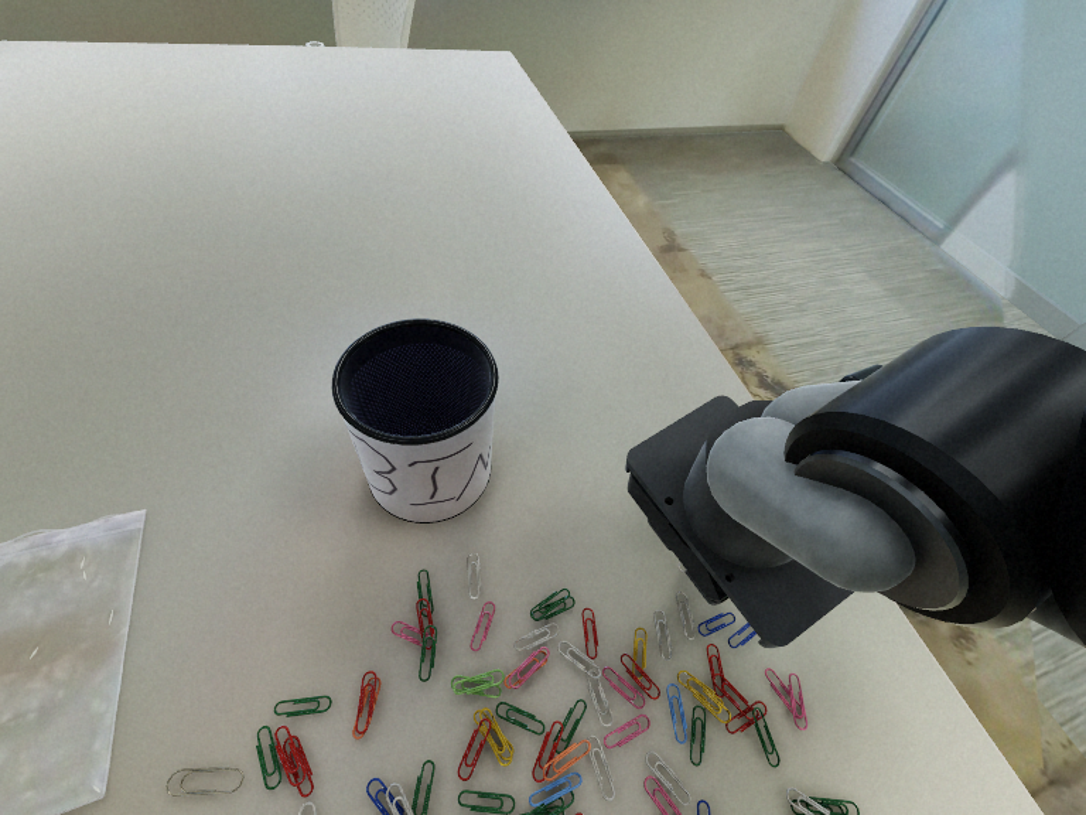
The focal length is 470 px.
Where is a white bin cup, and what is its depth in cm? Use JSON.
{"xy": [398, 401], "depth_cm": 32.0}
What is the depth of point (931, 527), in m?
0.095
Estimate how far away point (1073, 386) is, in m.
0.097
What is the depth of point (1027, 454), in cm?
9.1
